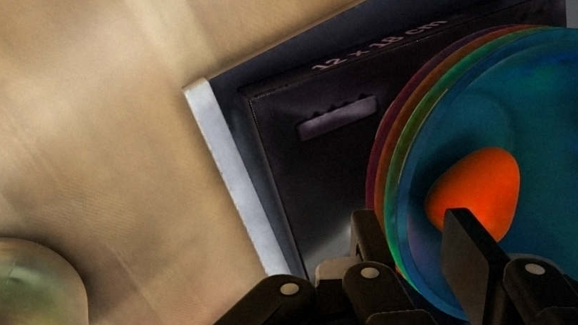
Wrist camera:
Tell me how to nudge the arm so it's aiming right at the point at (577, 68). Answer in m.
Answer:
0.078 meters to the right, then 0.041 meters up
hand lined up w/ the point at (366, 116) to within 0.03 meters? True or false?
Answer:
true
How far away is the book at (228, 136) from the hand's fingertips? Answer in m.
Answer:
0.141 meters
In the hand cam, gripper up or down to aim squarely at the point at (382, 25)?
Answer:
up
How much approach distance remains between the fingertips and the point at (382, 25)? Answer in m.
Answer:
0.148 meters
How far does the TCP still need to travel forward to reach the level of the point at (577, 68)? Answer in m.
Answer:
0.070 meters
